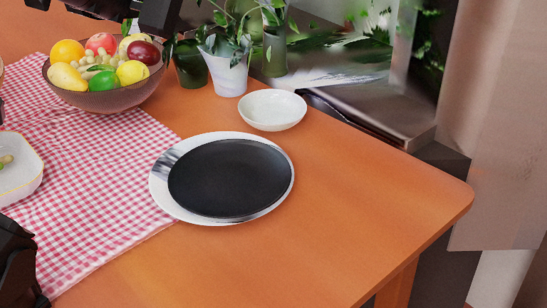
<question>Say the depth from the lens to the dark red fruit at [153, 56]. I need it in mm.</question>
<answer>1067</answer>
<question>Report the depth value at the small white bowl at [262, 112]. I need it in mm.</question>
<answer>1117</answer>
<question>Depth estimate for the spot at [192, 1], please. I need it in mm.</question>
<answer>1621</answer>
